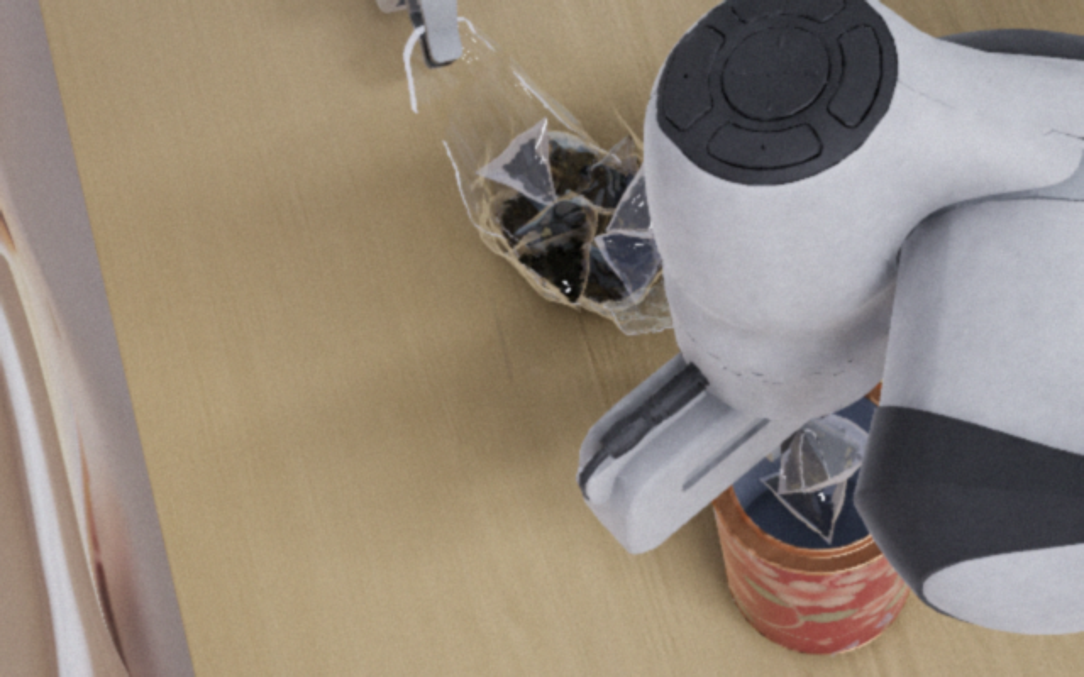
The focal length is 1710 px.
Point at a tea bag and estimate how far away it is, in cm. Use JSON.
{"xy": [564, 146], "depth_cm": 100.2}
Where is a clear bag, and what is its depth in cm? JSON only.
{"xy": [480, 134], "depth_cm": 102.3}
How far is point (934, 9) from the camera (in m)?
1.071
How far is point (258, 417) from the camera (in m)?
1.034
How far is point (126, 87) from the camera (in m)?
1.142
